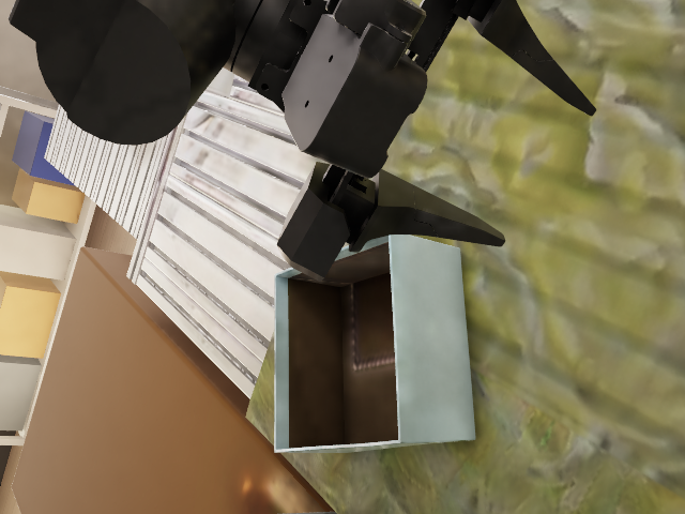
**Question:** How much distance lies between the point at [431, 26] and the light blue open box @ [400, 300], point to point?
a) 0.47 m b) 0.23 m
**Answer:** b

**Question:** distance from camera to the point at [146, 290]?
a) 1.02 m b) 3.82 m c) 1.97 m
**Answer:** a

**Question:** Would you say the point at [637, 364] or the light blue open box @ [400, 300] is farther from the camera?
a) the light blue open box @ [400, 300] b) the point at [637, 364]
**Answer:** a

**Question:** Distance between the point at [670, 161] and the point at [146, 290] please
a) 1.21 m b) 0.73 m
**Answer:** b

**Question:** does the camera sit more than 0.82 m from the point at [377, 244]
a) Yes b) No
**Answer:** b

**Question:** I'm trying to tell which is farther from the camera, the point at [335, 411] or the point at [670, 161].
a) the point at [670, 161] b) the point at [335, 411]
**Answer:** b

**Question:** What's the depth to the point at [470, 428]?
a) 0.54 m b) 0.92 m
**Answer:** a

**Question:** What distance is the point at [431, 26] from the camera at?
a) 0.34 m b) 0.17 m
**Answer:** a

